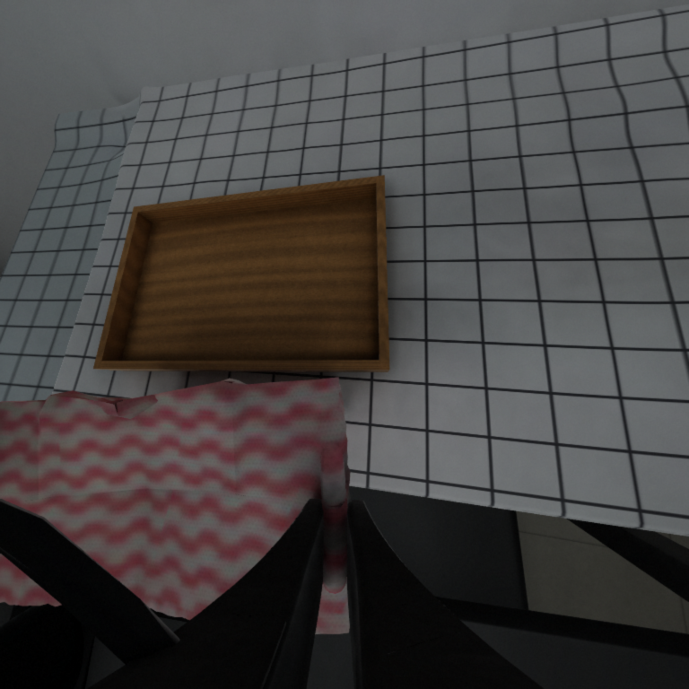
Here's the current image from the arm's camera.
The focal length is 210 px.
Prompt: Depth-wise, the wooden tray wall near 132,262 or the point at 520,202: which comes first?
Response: the point at 520,202

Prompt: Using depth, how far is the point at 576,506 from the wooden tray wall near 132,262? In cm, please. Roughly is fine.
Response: about 47 centimeters

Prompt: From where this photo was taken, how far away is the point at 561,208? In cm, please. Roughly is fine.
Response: about 20 centimeters

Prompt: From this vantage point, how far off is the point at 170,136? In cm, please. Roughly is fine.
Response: about 30 centimeters

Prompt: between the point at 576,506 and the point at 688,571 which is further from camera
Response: the point at 688,571

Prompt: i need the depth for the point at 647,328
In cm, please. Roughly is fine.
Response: about 17 centimeters

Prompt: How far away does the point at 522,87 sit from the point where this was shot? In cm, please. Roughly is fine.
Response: about 24 centimeters

